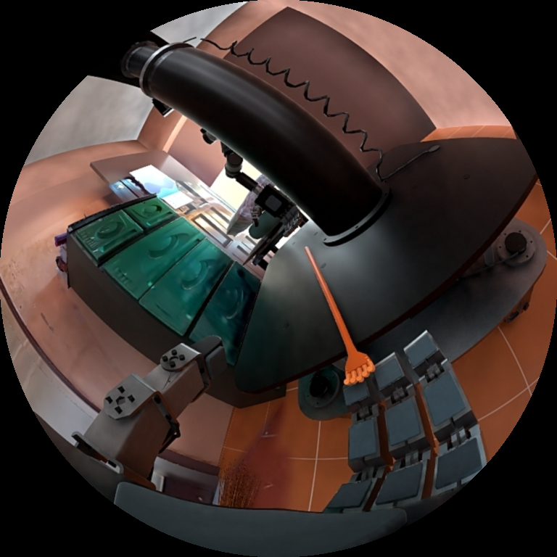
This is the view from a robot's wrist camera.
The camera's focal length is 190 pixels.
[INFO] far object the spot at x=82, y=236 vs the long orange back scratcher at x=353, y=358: the spot at x=82, y=236
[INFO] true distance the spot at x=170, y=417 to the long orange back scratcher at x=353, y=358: 148 mm
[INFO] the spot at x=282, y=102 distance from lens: 223 mm
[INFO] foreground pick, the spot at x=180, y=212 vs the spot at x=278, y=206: the spot at x=278, y=206
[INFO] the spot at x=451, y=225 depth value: 142 mm
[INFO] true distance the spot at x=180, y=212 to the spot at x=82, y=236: 1002 mm
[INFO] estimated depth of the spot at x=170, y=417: 81 mm
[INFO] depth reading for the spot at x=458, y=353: 181 mm
